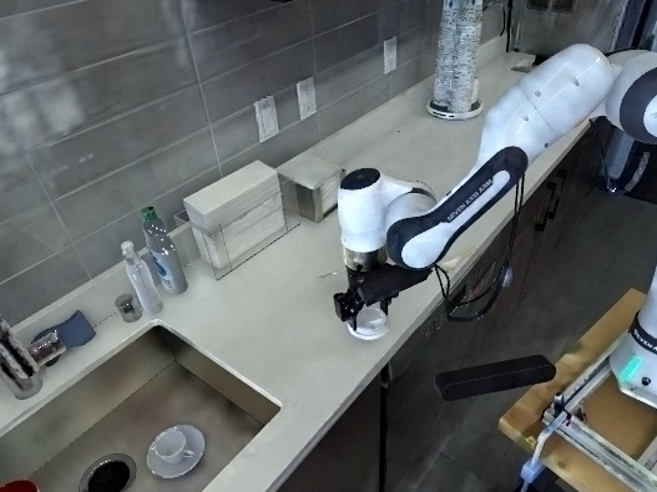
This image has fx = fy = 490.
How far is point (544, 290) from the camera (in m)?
2.41
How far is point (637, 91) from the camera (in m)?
0.65
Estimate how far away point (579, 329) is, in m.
2.21
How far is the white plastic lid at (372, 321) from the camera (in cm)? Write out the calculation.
Real size ~ 8.1 cm
Endpoints: (359, 338), (382, 310)
Size in pixels = sqrt((382 - 359)**2 + (338 - 310)**2) = 36 px
Depth = focal length * real size / size in pixels = 490 * 8.1 / 36 = 110.2 cm
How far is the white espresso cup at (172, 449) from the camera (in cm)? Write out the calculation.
Real size ~ 6.7 cm
Endpoints: (164, 433), (179, 460)
Size in pixels = sqrt((179 - 164)**2 + (460 - 433)**2) = 31 px
Depth = focal length * real size / size in pixels = 490 * 6.7 / 31 = 105.9 cm
